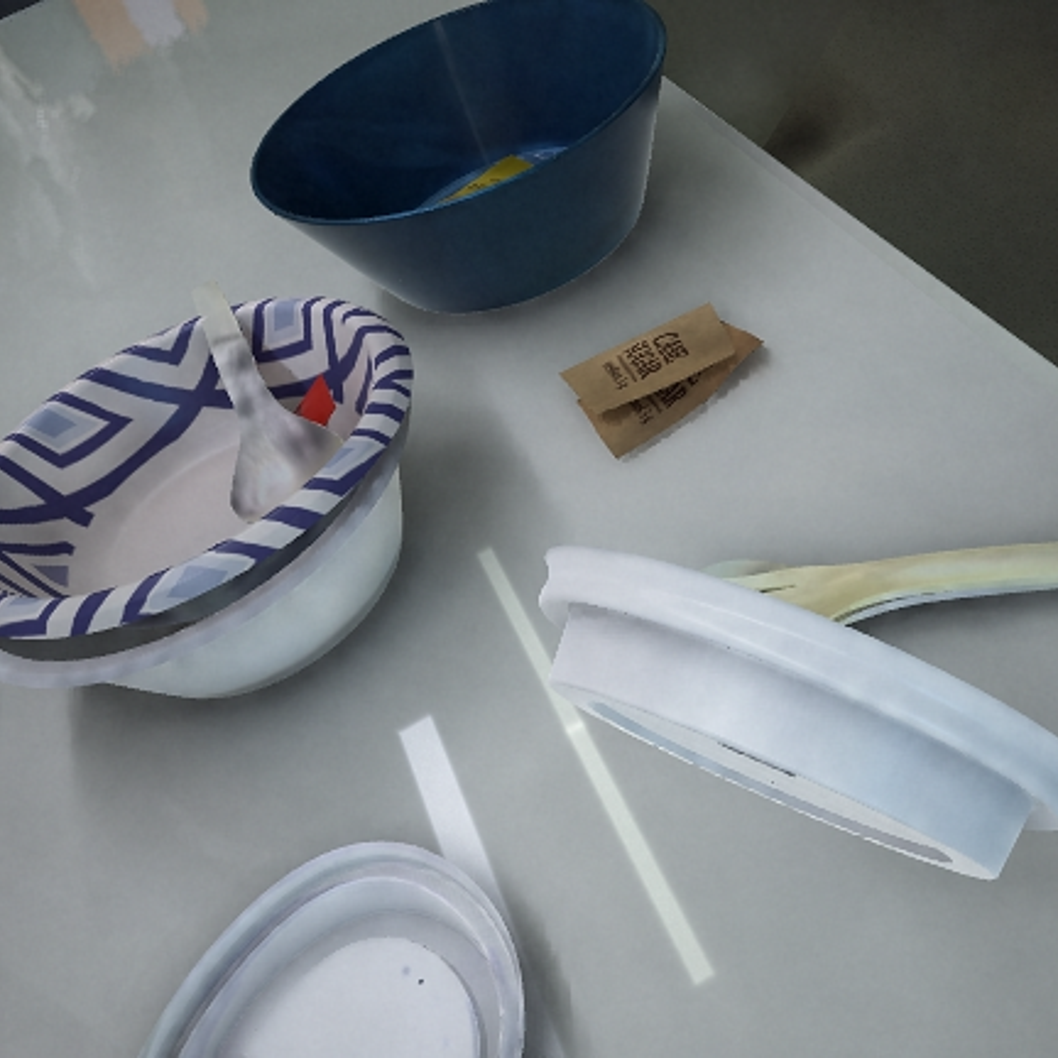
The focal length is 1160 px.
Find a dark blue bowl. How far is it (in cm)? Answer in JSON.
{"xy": [593, 143], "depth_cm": 41.1}
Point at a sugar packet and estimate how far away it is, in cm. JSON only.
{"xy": [672, 351], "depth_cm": 40.7}
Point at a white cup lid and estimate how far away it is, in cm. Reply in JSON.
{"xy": [780, 674], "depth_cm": 14.9}
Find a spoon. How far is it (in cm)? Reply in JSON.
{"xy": [285, 444], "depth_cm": 35.1}
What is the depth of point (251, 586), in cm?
33.3
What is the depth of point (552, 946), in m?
0.28
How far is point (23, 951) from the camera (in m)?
0.32
